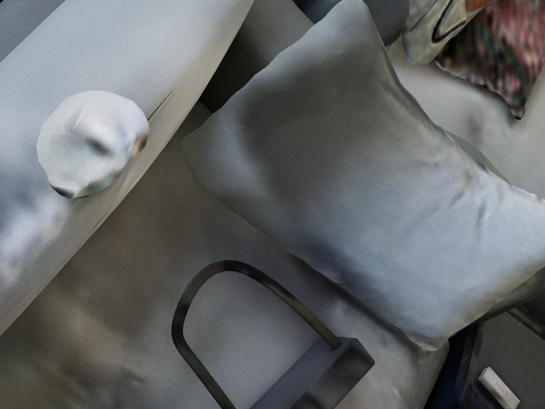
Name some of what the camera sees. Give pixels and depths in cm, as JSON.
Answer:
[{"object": "dark grey case", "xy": [328, 359], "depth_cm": 185.0}, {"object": "small white box", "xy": [490, 378], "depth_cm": 210.7}]

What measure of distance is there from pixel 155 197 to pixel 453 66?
2.079 feet

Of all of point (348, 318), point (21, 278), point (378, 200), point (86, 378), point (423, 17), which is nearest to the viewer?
point (21, 278)

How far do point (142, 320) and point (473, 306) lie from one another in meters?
0.498

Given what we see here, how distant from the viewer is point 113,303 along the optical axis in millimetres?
1825

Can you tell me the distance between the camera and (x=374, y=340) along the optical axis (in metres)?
2.062

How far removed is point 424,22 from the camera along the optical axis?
220.3 centimetres

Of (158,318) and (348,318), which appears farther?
(348,318)

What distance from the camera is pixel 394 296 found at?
1985 millimetres

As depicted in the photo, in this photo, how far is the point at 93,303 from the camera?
5.934 ft

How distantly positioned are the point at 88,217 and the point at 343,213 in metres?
0.438

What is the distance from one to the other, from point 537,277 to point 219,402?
60.6 centimetres

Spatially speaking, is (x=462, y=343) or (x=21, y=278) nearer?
(x=21, y=278)

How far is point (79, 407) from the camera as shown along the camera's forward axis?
67.96 inches

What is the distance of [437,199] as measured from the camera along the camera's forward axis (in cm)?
186.7

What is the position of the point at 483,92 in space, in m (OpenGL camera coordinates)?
(0.374, 0.198, -2.358)

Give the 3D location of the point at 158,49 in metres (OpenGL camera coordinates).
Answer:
(-0.144, 0.195, -1.681)

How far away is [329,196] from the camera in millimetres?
1874
